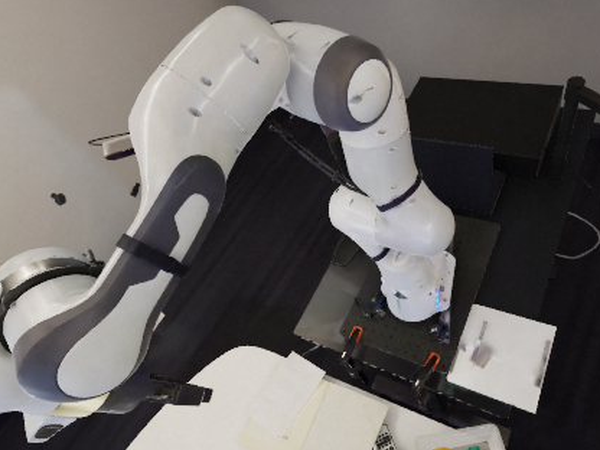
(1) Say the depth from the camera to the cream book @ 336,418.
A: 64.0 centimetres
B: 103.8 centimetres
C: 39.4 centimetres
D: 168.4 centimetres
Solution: B
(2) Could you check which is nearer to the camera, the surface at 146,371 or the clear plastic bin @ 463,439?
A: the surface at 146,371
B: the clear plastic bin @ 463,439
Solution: A
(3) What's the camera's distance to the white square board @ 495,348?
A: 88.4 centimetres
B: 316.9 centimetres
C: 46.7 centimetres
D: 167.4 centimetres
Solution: A
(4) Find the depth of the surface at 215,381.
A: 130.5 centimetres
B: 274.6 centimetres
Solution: A
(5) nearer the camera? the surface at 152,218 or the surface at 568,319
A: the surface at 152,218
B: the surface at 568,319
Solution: A
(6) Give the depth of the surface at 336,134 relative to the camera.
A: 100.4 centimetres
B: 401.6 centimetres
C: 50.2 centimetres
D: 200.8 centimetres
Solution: A
